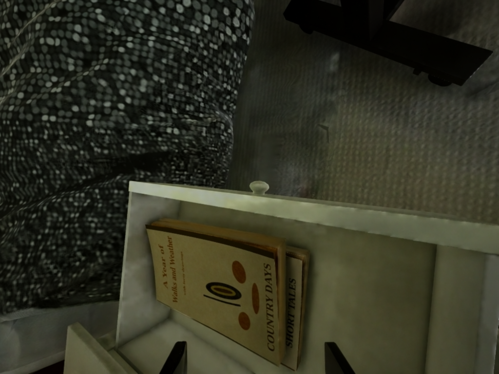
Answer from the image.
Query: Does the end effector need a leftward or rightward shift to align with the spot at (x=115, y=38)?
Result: Left
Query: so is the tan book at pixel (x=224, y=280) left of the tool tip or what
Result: Yes
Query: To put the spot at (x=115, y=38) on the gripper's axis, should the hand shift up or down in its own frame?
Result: Up
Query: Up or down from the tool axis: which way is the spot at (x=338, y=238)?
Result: Up
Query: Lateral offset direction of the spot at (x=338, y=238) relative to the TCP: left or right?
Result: Right
